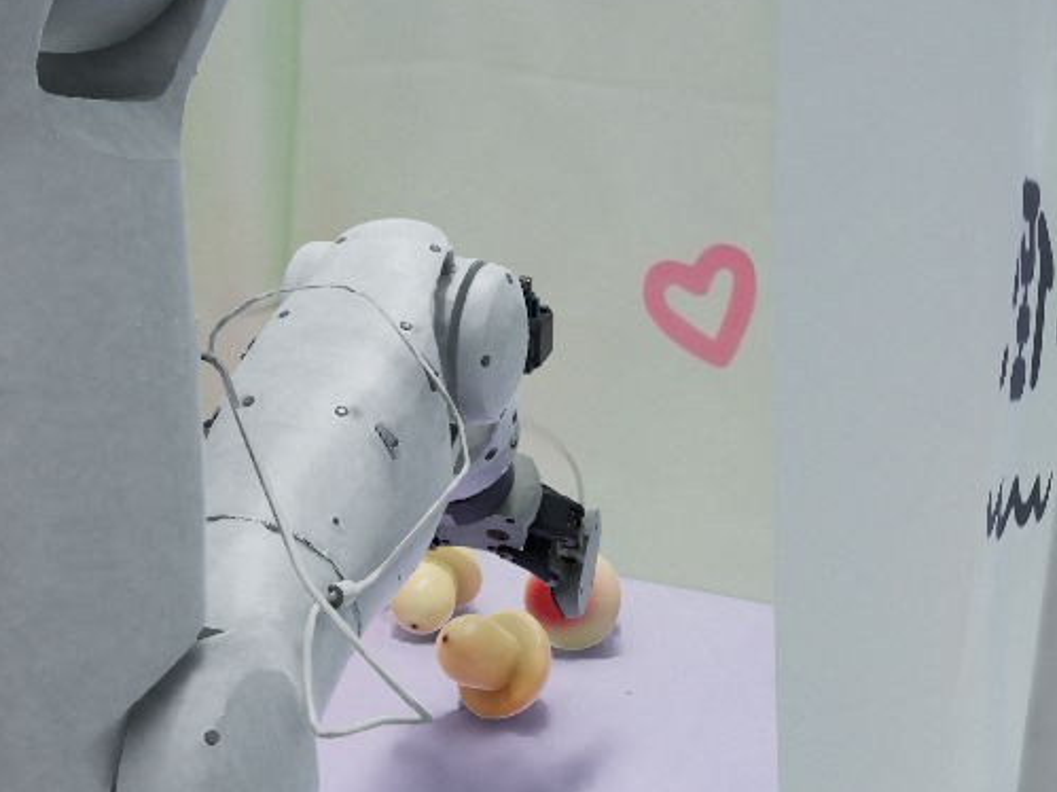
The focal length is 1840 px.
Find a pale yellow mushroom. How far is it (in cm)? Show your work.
Pixel: (509, 651)
Edges: (443, 671), (550, 657)
Size in the image = sqrt((550 - 443)^2 + (671 - 657)^2) = 108 px
True size: about 6.4 cm
Distance from the camera = focal length * true size / size in the image = 1840 * 6.4 / 108 = 109.0 cm
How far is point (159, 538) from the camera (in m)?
0.534
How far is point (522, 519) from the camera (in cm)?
95.3
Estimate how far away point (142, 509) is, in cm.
52.7
